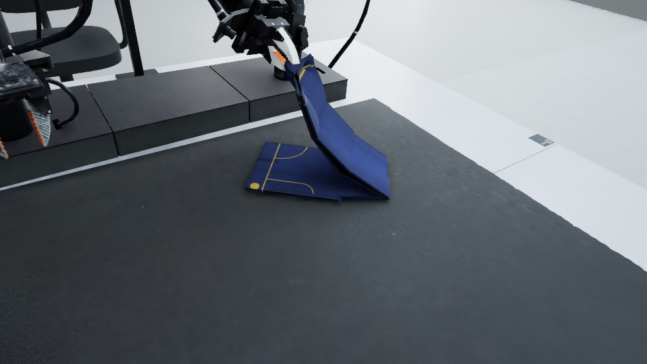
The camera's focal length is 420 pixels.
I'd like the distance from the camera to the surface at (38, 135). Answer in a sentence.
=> Its depth is about 48.2 cm.
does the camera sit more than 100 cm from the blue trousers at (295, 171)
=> nope
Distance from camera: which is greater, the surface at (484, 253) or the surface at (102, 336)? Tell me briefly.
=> The surface at (484, 253).
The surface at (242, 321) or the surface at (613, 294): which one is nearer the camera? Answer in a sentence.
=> It looks like the surface at (242, 321) is nearer.
